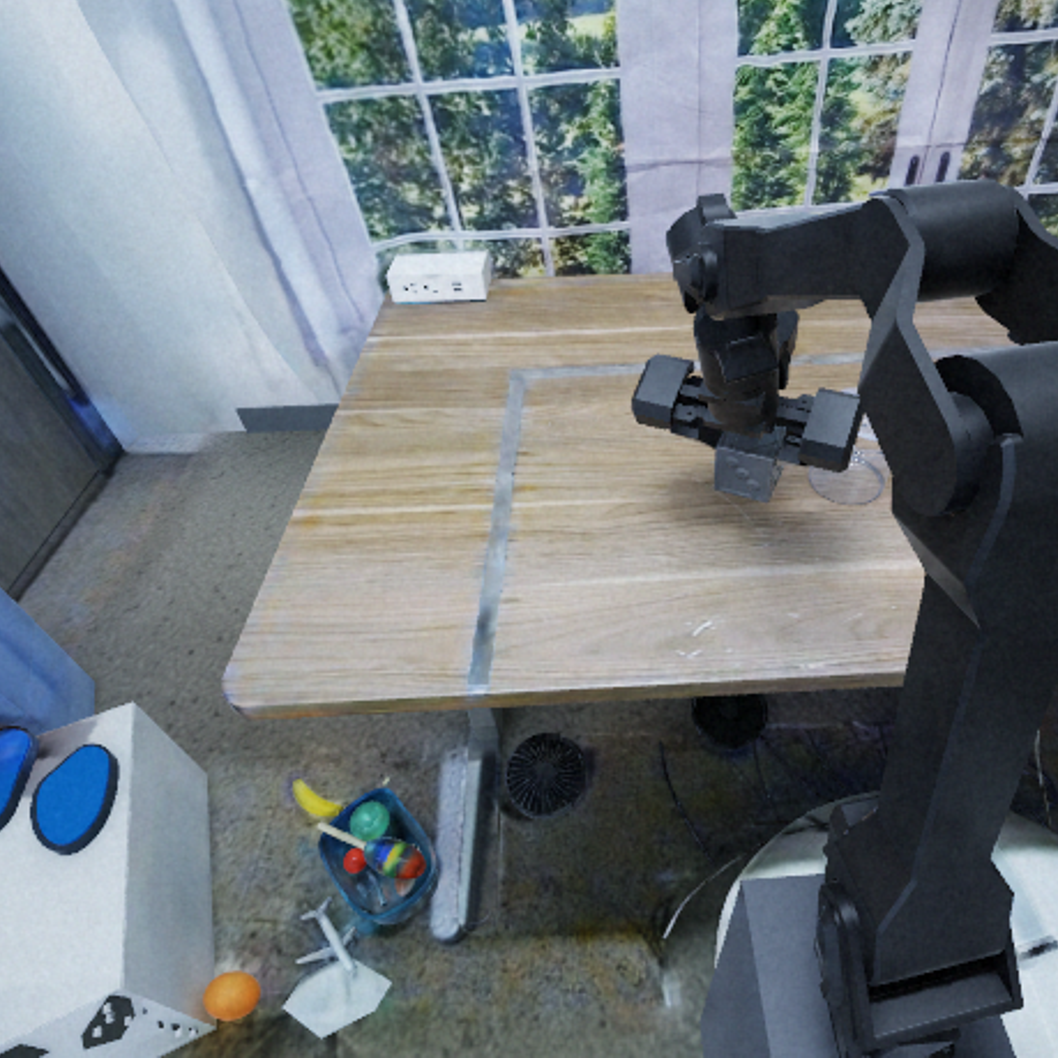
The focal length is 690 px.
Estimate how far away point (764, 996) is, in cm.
41.6
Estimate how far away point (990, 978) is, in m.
0.345
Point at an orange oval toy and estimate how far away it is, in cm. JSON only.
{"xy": [238, 992], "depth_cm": 107.3}
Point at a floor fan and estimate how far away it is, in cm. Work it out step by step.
Position in the image: (545, 791)
Endpoints: (546, 733), (546, 817)
Apparent size = 817 − 733 = 84 px
True size ≈ 15.9 cm
Distance = focal length × true size / apparent size = 690 × 15.9 / 84 = 130.6 cm
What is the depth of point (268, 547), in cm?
184.4
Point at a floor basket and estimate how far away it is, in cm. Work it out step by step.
Position in the image: (372, 826)
Endpoints: (347, 807), (414, 914)
Apparent size = √((414 − 347)² + (914 − 807)²) = 126 px
True size ≈ 22.3 cm
Distance = focal length × true size / apparent size = 690 × 22.3 / 126 = 122.1 cm
